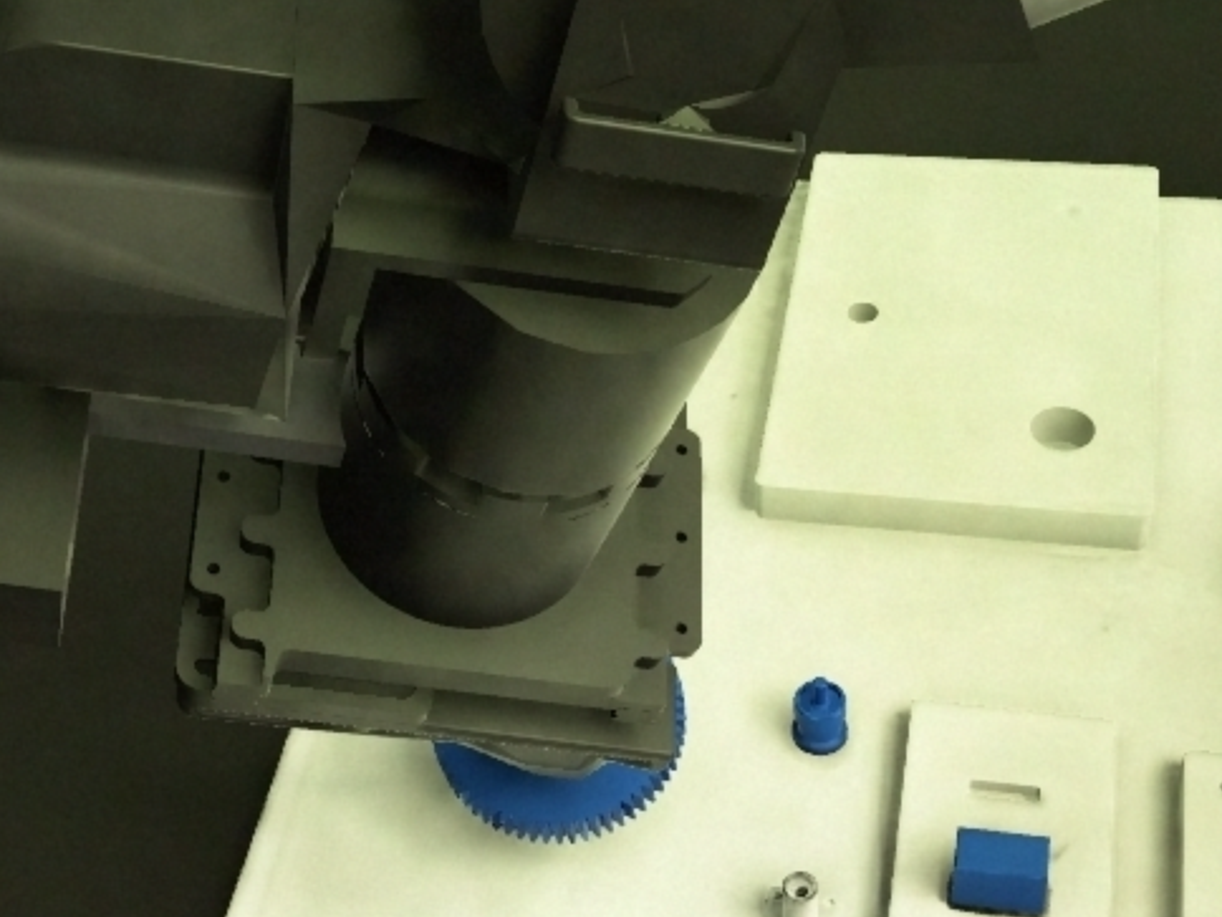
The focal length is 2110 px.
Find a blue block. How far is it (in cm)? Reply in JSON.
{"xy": [1018, 885], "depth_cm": 48.2}
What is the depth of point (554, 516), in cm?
35.9
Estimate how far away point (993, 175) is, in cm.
66.2
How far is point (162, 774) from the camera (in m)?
0.571
